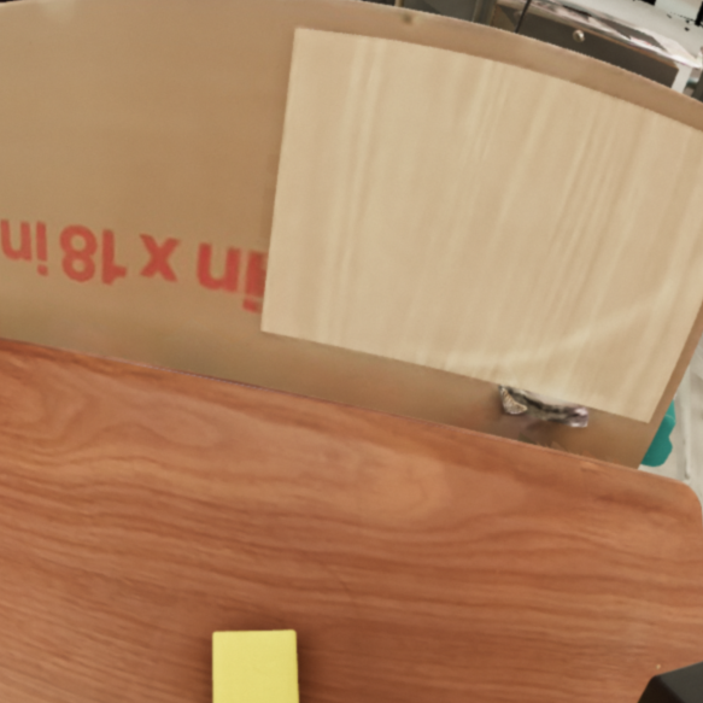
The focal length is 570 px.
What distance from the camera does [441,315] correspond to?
27.7 centimetres

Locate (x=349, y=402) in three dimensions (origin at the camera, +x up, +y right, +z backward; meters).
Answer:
(-0.027, -0.001, -0.304)

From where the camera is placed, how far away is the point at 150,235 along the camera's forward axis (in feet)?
0.903

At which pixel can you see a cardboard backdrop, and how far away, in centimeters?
(11, 176), 26.5 centimeters

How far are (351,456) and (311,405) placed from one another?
30 millimetres

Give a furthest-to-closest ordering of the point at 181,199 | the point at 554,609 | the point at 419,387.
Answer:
the point at 419,387, the point at 181,199, the point at 554,609

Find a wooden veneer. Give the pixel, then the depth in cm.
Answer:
(499, 168), 24.3 cm

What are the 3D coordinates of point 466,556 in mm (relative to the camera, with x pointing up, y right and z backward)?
(-81, 48, -218)

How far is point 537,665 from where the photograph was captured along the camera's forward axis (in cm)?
19.2

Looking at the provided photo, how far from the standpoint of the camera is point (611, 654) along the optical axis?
0.649 feet

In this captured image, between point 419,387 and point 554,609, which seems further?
point 419,387

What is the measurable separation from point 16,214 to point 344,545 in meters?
0.248

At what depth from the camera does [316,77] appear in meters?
0.234

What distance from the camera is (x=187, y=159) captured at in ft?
0.843

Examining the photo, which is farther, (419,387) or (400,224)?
(419,387)

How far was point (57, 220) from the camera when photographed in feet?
0.902

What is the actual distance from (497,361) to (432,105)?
127mm

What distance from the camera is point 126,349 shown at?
11.98 inches

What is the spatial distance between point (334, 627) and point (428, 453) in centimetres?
8.6
